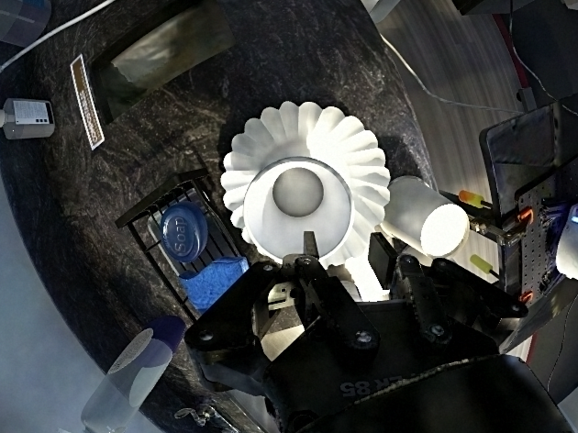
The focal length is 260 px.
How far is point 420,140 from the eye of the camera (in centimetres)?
30.4

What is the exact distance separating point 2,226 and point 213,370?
473mm

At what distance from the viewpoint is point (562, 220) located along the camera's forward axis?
359 millimetres

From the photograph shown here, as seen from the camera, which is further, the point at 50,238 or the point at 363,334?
the point at 50,238

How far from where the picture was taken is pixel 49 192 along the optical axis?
34.2cm

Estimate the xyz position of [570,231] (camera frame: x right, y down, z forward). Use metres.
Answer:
(0.580, 0.030, 0.307)

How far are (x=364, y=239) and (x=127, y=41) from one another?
469mm

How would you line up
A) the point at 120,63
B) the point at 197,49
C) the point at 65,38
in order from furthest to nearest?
the point at 197,49 → the point at 120,63 → the point at 65,38

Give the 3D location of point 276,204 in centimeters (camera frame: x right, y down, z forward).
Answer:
(-1.5, -1.5, 30.7)

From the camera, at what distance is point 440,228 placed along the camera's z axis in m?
0.23

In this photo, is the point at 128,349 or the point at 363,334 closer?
the point at 363,334

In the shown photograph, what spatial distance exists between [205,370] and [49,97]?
0.55 m

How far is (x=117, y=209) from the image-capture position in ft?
1.14

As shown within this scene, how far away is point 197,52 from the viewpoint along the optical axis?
505 millimetres

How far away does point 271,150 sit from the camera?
0.31 m

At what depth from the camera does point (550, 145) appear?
334mm

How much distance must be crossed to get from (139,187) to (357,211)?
30.5 cm

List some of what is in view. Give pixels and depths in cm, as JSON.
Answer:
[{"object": "white cable", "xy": [79, 17], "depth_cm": 21.3}, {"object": "white cup", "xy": [283, 200], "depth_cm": 30.4}, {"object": "clear soap bottle", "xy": [15, 122], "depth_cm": 22.0}, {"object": "dish soap bottle", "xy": [125, 396], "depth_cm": 21.8}, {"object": "black wire sponge rack", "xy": [147, 209], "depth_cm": 30.7}]
